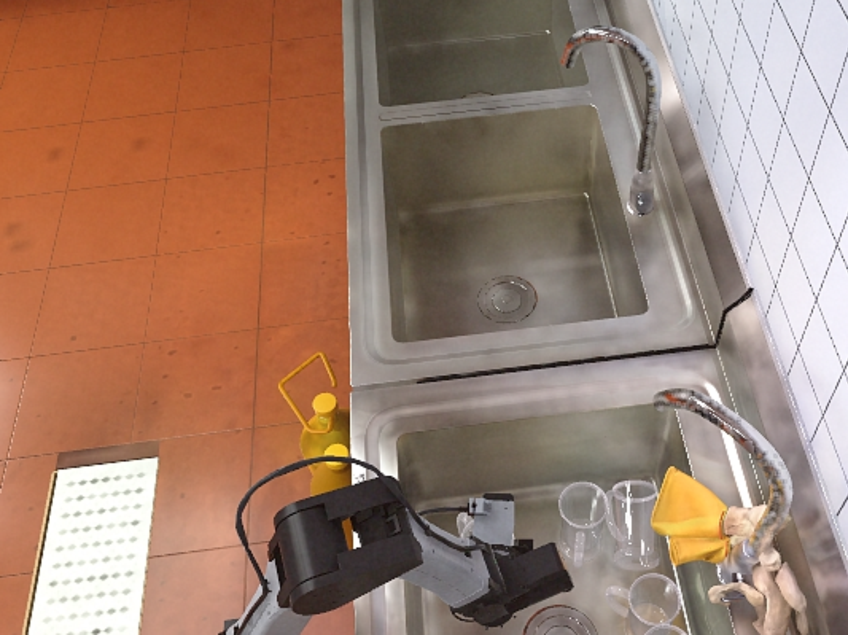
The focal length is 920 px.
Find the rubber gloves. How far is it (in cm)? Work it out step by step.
Position in the image: (696, 521)
Endpoints: (685, 563), (714, 494)
Apparent size = sqrt((714 - 685)**2 + (563 - 494)**2) = 75 px
True size ~ 10.0 cm
Depth = focal length * true size / apparent size = 920 * 10.0 / 75 = 122.7 cm
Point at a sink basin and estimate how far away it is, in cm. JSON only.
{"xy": [525, 435], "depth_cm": 139.8}
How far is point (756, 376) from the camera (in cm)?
126.0
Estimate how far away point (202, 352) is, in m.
2.427
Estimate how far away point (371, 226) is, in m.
1.590
